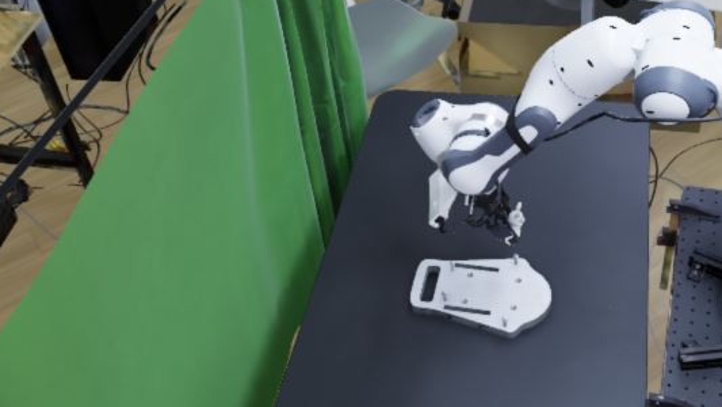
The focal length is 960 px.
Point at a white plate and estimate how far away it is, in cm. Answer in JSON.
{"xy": [504, 308], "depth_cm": 191.0}
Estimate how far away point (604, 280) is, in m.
1.963
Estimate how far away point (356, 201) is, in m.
2.200
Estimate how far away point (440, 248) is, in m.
2.070
